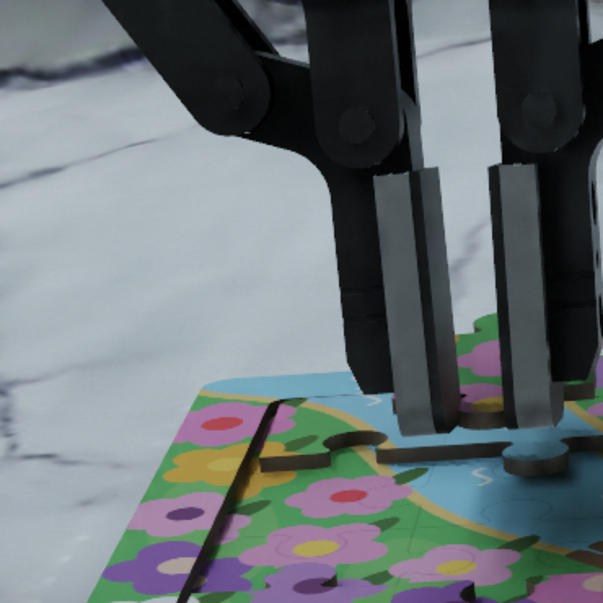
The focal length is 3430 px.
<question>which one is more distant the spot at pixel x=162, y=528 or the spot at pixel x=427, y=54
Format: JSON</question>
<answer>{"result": "spot at pixel x=427, y=54"}</answer>
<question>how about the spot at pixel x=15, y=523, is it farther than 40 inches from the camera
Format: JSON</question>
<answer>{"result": false}</answer>
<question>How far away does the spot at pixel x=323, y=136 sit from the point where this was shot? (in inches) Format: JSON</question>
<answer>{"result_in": 18.9}</answer>
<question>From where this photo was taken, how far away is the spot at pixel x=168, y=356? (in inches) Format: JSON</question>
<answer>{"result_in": 24.8}</answer>
